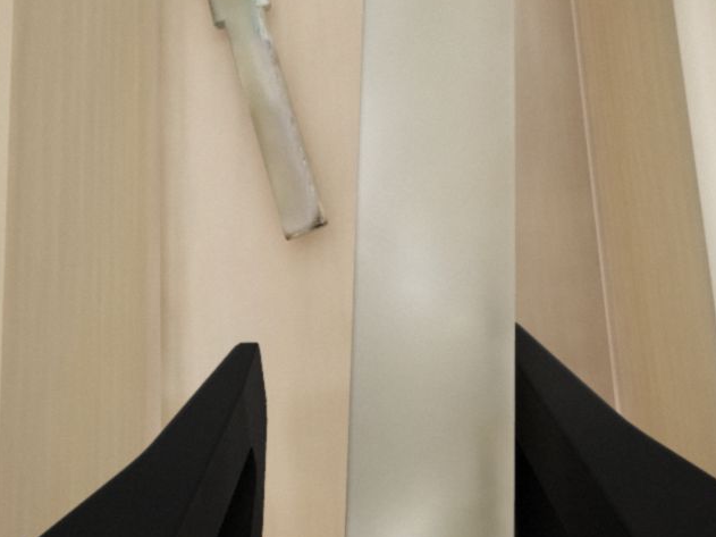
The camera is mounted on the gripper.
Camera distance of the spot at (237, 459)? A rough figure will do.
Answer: Around 9 cm.
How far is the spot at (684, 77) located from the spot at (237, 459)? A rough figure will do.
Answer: Around 12 cm.
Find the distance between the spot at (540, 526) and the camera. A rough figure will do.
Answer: Around 10 cm.
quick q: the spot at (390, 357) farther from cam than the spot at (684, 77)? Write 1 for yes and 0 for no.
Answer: 0
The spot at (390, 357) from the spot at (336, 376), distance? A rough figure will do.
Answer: Around 17 cm.
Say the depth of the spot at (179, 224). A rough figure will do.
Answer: Around 27 cm.
